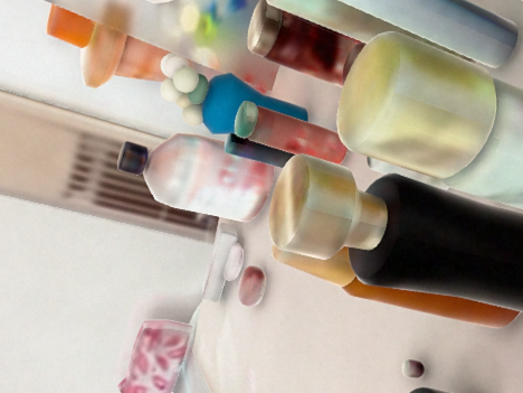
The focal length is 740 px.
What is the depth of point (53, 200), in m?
0.928
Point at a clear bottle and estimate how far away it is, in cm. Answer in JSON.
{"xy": [184, 161], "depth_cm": 75.8}
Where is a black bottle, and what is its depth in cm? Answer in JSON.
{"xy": [490, 246], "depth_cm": 30.5}
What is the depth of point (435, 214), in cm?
29.2
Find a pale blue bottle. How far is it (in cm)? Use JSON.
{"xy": [419, 2], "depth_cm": 42.0}
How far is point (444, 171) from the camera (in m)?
0.242
